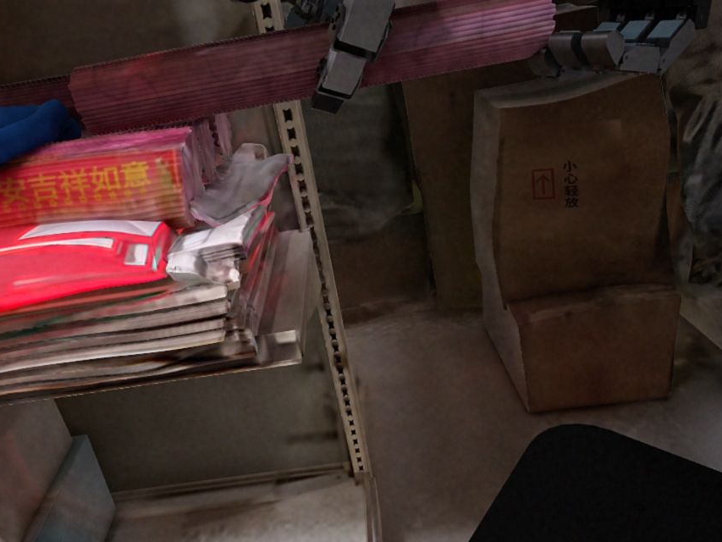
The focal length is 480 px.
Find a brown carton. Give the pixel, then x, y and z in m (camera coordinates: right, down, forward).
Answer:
(566, 334), at (0.451, 0.138, 1.082)

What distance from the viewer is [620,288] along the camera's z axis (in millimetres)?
1083

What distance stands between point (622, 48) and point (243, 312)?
0.415m

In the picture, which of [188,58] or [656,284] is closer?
[188,58]

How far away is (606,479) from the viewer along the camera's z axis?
606mm

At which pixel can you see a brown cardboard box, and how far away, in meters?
[558, 207], 1.015 meters

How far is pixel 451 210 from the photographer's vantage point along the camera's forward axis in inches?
57.14

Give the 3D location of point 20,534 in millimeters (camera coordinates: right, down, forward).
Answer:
(-502, 389, 694)

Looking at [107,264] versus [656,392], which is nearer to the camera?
[107,264]

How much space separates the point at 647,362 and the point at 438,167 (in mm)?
712

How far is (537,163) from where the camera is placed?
996mm

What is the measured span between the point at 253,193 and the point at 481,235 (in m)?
0.773

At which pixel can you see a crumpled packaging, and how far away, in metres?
[231, 231], 0.445 metres

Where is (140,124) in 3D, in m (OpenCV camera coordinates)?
(-0.221, -0.148, 0.477)

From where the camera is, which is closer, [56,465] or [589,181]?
[56,465]

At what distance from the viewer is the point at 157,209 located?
0.445 metres

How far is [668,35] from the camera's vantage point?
1.517 ft

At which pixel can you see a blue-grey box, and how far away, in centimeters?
(68, 516), 78.9 centimeters

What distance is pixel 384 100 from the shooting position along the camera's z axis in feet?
4.398

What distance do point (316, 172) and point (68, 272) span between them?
1065 mm

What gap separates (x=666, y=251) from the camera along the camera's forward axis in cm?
105.0
